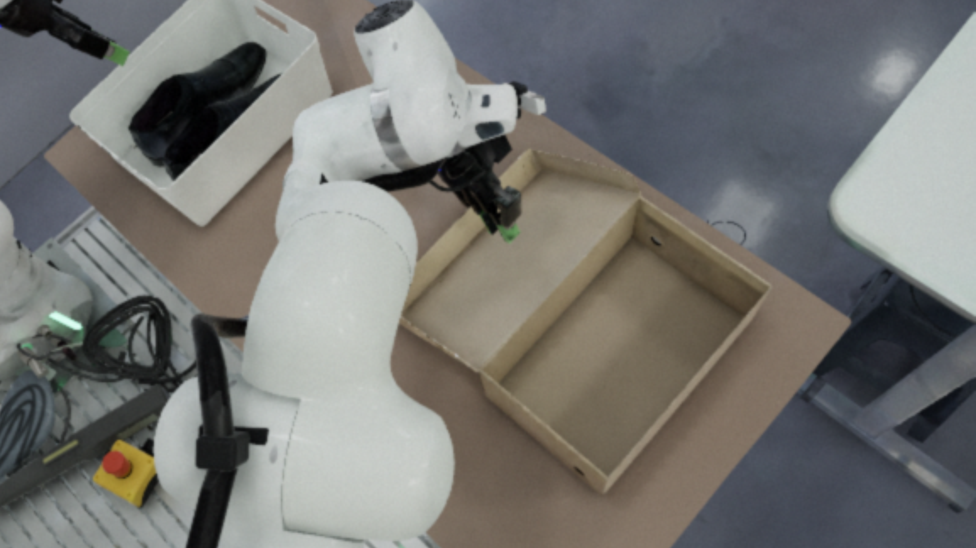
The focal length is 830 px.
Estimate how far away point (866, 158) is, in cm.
119.3
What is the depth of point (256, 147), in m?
1.313
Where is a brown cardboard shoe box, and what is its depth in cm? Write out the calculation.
Pixel: (631, 340)
Edges: (491, 400), (656, 206)
Size in the image = sqrt((656 - 491)^2 + (400 - 206)^2) = 255 px
Actual size: about 34.4 cm
Distance from the camera = focal length * actual size / size in the image = 830 * 34.4 / 255 = 112.0 cm
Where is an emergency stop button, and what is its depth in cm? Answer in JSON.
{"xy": [129, 471], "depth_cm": 125.5}
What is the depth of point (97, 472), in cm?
126.9
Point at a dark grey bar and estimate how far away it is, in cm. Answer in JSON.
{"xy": [4, 493], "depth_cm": 128.6}
